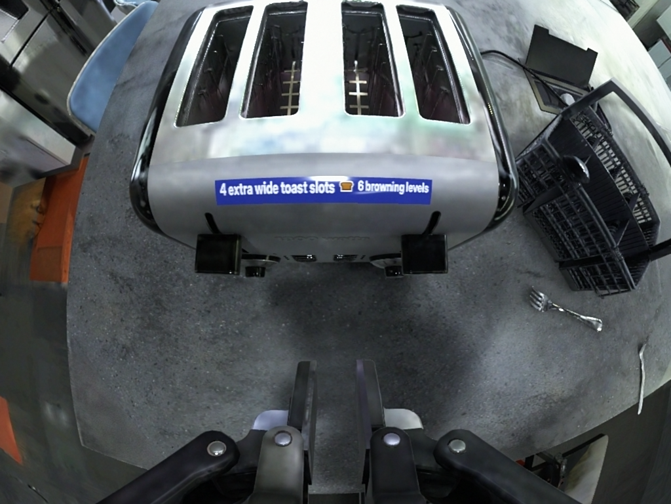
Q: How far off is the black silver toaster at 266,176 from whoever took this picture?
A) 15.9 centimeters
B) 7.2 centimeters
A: A) 15.9 centimeters
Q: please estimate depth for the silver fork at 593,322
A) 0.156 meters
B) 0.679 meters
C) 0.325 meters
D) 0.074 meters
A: C) 0.325 meters
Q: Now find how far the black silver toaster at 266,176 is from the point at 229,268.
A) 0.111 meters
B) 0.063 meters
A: B) 0.063 meters
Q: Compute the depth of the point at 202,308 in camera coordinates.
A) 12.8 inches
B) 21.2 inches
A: A) 12.8 inches
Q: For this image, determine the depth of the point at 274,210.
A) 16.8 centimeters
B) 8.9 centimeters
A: A) 16.8 centimeters
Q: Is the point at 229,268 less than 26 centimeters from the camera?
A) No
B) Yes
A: B) Yes
